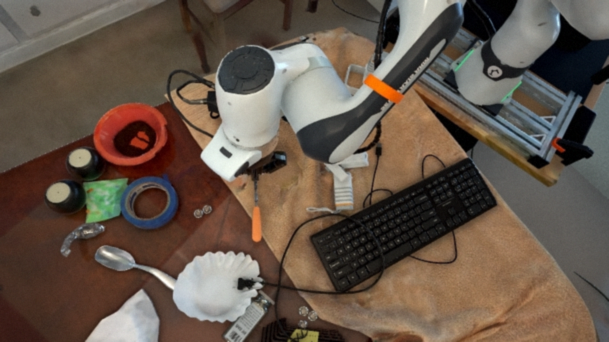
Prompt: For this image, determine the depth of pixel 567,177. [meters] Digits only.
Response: 1.83

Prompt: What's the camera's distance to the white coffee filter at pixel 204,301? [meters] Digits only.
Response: 0.68

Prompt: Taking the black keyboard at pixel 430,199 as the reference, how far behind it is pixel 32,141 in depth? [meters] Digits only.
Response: 0.74

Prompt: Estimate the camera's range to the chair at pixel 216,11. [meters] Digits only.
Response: 1.40

